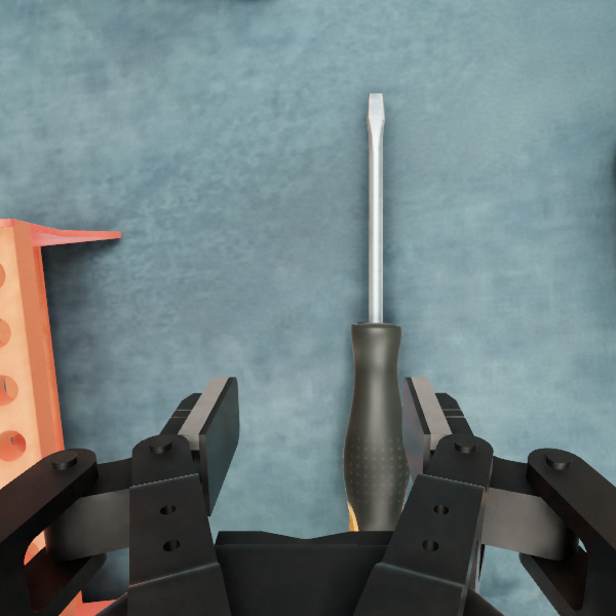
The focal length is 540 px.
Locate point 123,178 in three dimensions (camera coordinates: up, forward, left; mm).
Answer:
(59, 247, 83)

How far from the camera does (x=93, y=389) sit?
0.256m

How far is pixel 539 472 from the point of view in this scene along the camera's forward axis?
4.24 inches

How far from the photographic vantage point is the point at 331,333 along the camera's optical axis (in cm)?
24.8

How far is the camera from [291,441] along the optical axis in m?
0.253

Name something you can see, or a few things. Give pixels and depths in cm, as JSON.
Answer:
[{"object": "black handled screwdriver", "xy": [370, 467], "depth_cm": 22.3}, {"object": "orange holder", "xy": [14, 296], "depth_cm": 19.2}]

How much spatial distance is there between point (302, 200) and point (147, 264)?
7.7 centimetres

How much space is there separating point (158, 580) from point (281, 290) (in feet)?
0.584

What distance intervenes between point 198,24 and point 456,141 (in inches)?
5.03

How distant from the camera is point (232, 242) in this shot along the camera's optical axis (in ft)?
0.810

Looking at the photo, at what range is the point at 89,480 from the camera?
0.116 m

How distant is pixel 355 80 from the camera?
23.8 centimetres

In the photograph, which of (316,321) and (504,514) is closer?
(504,514)

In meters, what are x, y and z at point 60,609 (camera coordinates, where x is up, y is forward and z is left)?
(-0.058, 0.110, 0.048)

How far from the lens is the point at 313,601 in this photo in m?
0.081

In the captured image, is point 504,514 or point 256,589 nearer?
point 256,589

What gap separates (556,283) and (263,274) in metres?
0.135

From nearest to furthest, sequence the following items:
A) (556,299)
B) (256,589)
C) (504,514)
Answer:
(256,589) → (504,514) → (556,299)
